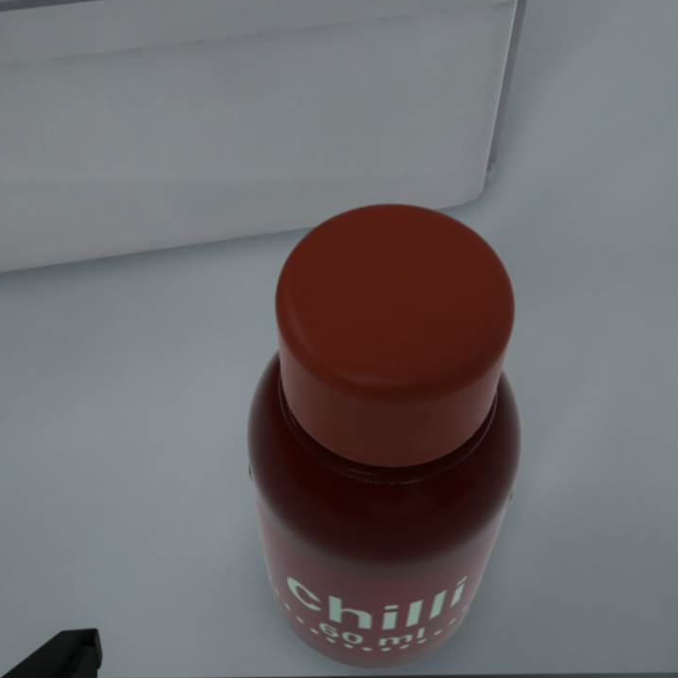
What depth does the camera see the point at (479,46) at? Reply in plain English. The range from the camera to the point at (479,46) is 20.6 centimeters.
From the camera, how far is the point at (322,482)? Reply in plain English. In camera coordinates, the point at (322,482) has a depth of 13.0 centimeters.
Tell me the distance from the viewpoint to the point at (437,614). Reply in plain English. From the lens, the point at (437,614) is about 16.4 centimeters away.
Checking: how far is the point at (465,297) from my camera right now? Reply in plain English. The point at (465,297) appears at a camera distance of 11.5 centimeters.
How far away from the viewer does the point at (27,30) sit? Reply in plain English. The range from the camera to the point at (27,30) is 17.9 centimeters.
